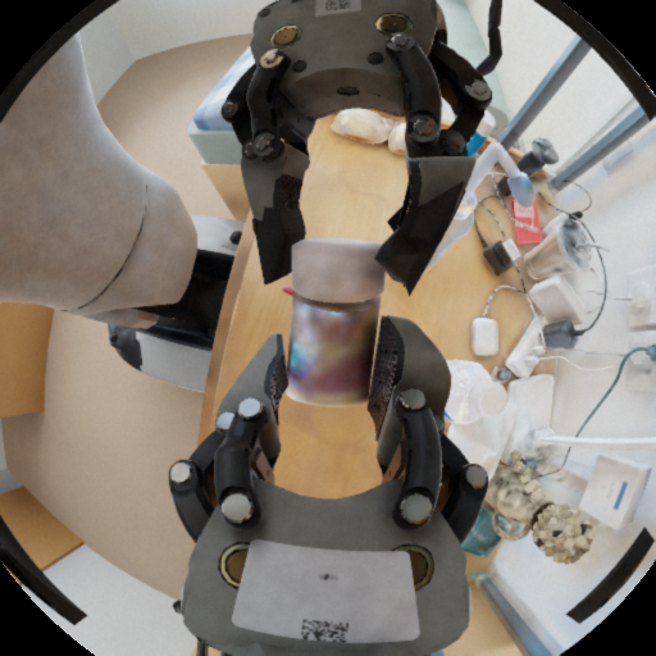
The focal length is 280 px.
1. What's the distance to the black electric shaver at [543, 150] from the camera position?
The black electric shaver at [543, 150] sits about 0.268 metres away.
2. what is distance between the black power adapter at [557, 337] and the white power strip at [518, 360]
Close to 0.077 metres.
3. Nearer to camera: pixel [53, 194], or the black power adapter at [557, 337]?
Looks like pixel [53, 194].
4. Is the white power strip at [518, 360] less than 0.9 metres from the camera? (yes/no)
yes
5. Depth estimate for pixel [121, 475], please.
It's 1.089 metres away.
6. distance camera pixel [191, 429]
About 1.115 metres from the camera.
